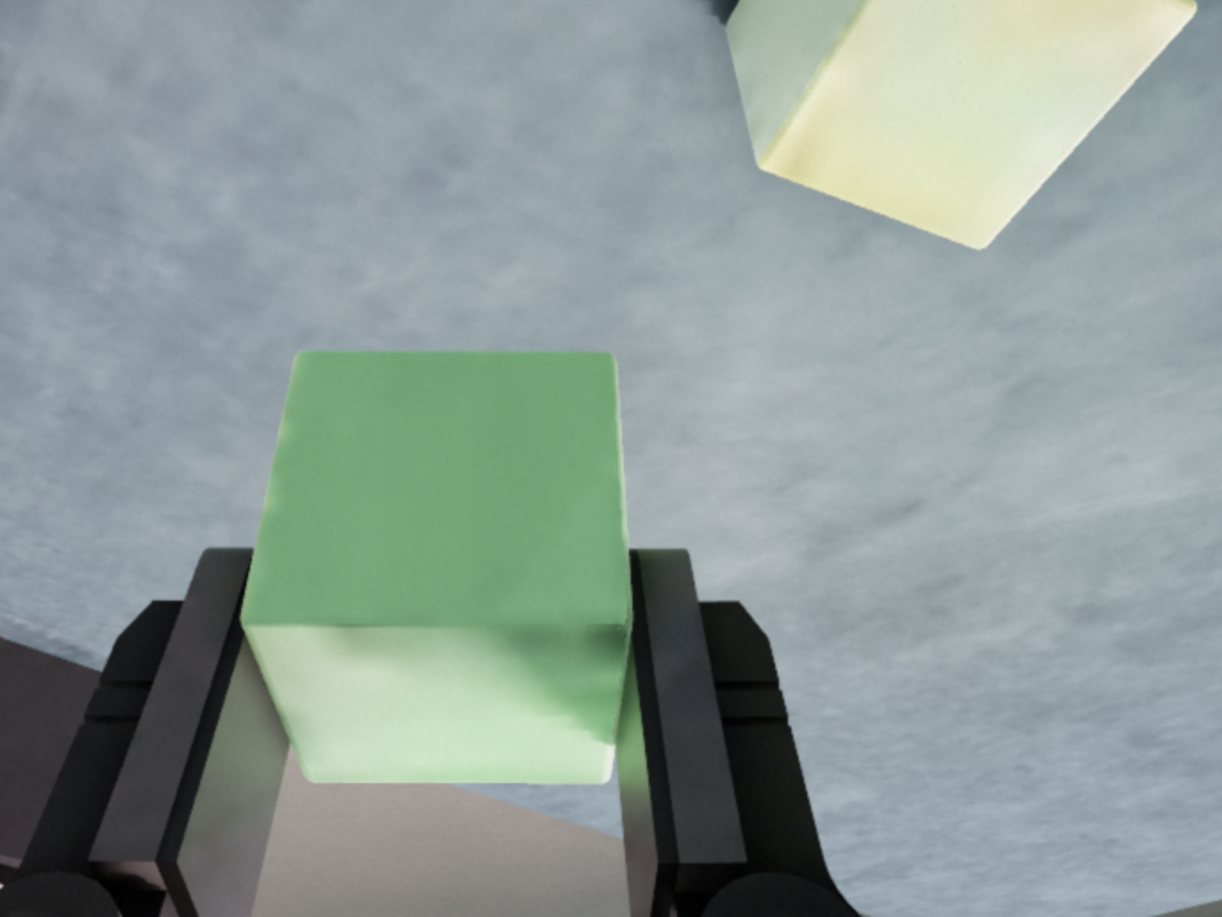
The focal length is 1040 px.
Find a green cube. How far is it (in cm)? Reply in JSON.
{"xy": [404, 522], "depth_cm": 9.8}
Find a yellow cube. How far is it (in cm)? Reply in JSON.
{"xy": [974, 34], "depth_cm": 11.3}
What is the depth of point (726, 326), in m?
0.191
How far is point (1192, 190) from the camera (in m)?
0.168
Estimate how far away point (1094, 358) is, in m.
0.197
